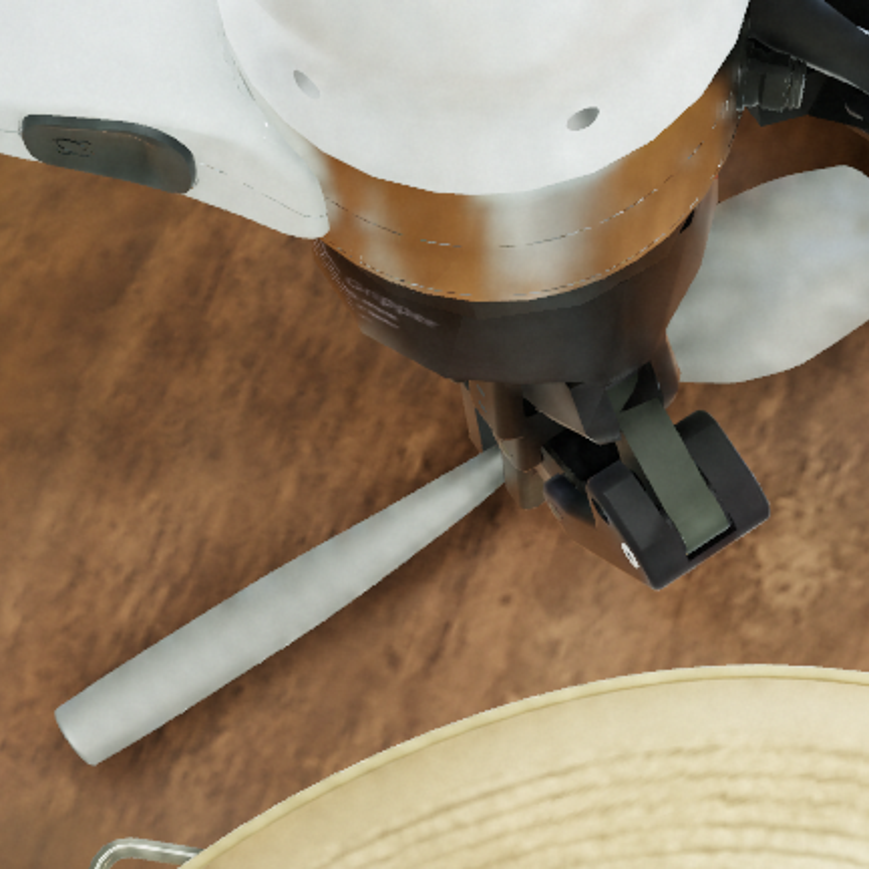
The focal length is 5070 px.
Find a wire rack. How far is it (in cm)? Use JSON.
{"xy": [149, 849], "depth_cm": 79.6}
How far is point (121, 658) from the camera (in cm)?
103.1
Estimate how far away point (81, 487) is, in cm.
104.6
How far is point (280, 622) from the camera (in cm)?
101.5
